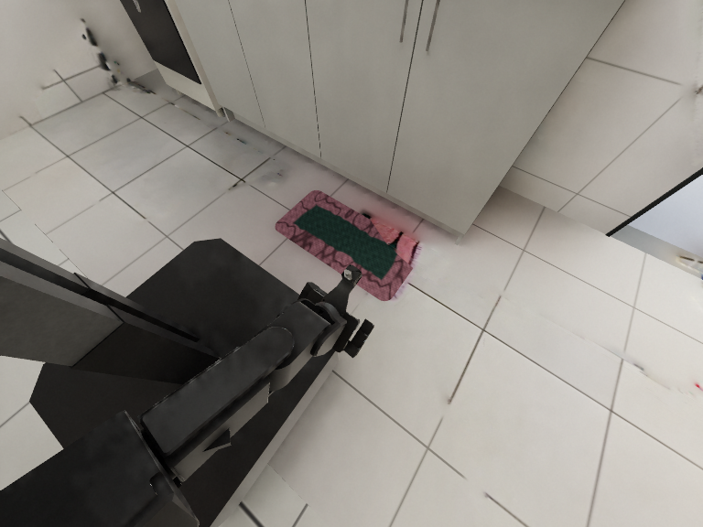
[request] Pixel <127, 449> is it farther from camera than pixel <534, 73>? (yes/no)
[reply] no
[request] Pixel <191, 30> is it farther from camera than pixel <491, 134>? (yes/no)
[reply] yes
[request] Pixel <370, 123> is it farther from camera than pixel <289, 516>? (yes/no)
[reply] yes
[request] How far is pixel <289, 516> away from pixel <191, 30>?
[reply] 1905 millimetres
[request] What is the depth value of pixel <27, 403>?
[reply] 842 millimetres
